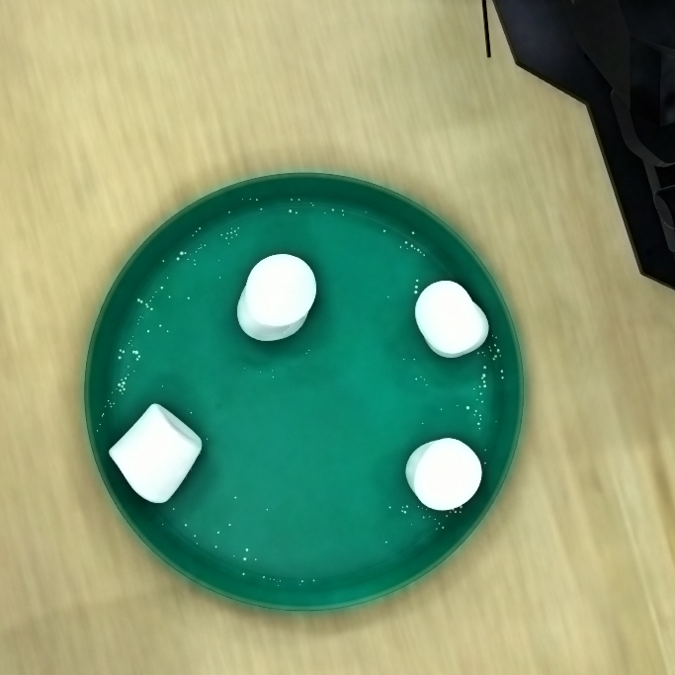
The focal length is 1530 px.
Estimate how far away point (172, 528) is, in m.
0.651
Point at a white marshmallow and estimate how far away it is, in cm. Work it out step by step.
Position in the image: (168, 459)
Opposite edges: (129, 429), (183, 479)
Size in the image = √((183 − 129)² + (479 − 429)²) = 74 px
Real size ≈ 3.1 cm
Distance from the camera = focal length × real size ÷ size in the image = 1530 × 3.1 ÷ 74 = 64.1 cm
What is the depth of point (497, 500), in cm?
66.5
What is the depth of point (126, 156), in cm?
66.6
